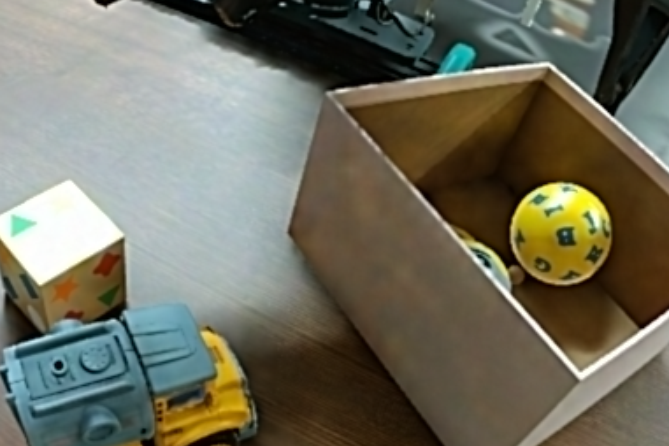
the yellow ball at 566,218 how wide 2.5 inches
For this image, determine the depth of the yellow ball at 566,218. 14.5 inches
